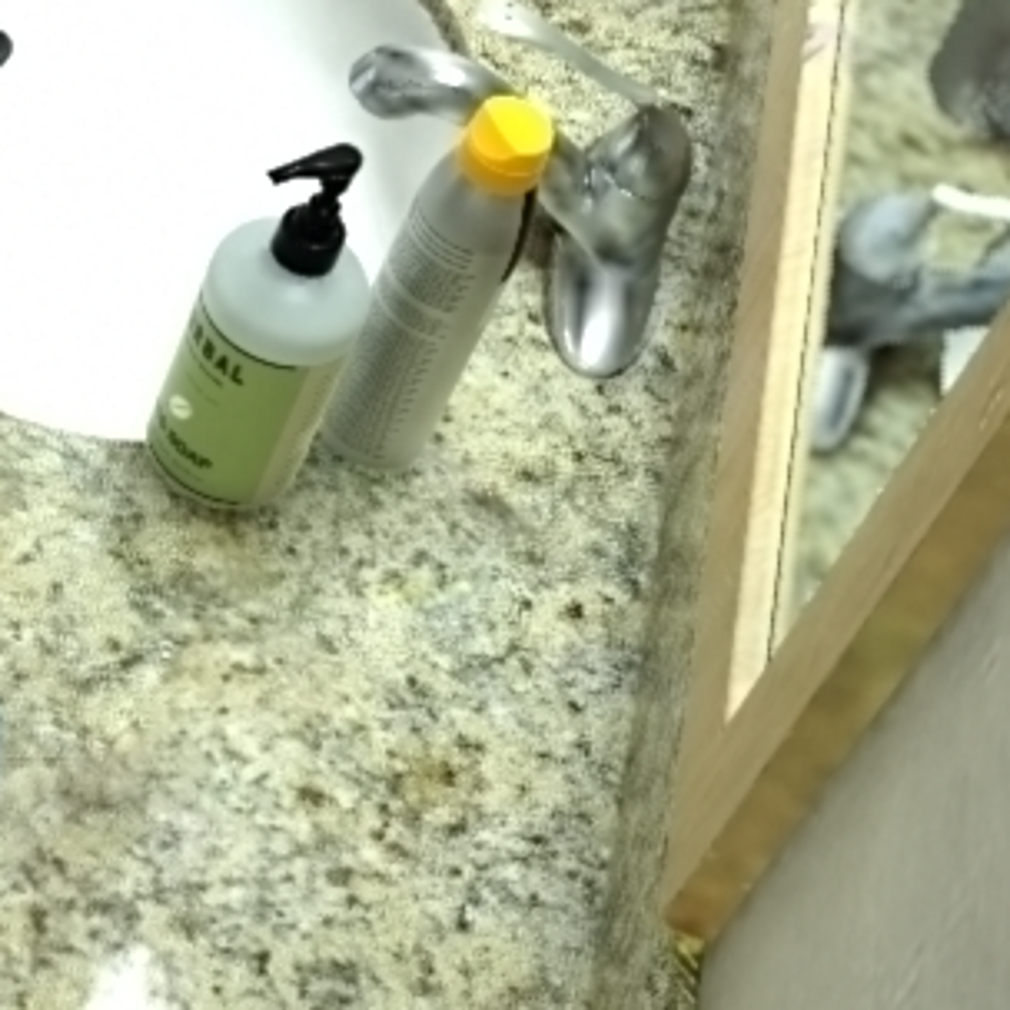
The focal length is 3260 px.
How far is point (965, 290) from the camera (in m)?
1.106
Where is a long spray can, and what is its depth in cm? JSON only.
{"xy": [453, 307], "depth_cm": 133.5}
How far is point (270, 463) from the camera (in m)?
1.355
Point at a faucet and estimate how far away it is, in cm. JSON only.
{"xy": [616, 244], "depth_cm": 150.1}
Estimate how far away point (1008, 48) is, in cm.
115.9
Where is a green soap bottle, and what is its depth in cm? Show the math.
Location: (254, 400)
Endpoints: (182, 332), (331, 398)
Span in the image = √((331 − 182)² + (398 − 332)²) = 163 px
Actual span ≈ 6.7 cm
Depth = focal length × actual span / span in the image = 3260 × 6.7 / 163 = 134.0 cm
